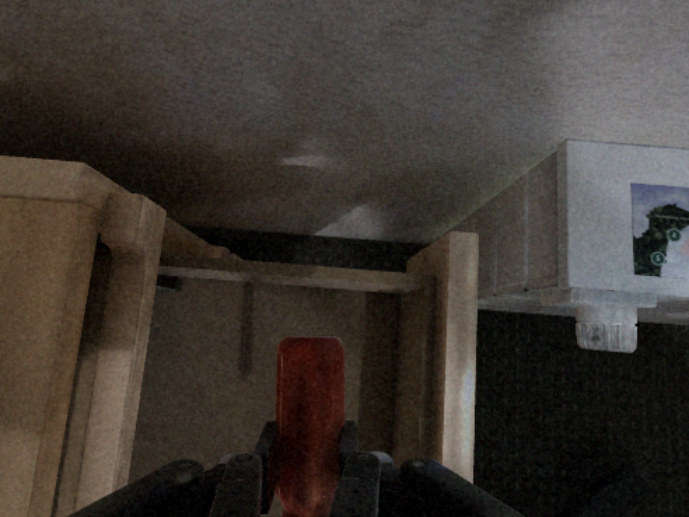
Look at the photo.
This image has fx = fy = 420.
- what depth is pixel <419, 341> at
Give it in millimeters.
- 285 millimeters
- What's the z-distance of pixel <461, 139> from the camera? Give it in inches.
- 14.2 inches
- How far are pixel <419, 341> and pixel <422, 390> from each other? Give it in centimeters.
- 3.2 centimeters
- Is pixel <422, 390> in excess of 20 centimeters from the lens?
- yes
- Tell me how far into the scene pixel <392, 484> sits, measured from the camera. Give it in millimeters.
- 137 millimeters
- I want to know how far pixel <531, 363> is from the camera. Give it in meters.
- 0.922 meters
